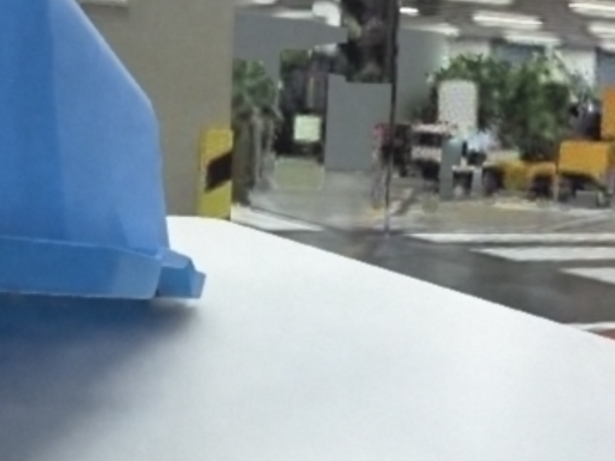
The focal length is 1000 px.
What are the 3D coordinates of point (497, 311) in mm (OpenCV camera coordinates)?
(80, 34, 425)

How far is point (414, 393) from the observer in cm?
28.7

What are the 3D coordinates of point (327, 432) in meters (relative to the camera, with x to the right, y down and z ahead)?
(0.005, 0.049, 0.246)

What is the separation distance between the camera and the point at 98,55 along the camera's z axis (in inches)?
10.48

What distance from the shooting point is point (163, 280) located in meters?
0.336

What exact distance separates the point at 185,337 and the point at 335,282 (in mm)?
148

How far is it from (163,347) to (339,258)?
249 mm

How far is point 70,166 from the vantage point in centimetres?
21.9

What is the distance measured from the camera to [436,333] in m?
0.372

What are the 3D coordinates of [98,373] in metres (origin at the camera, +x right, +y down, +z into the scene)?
(-0.061, 0.042, 0.290)

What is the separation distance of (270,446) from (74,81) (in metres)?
0.097

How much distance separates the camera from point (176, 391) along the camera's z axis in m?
0.275

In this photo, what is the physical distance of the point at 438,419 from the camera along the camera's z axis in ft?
0.863

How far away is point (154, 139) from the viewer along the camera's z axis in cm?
37.4

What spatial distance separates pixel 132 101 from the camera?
322 mm

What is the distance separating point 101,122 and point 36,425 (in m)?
0.081
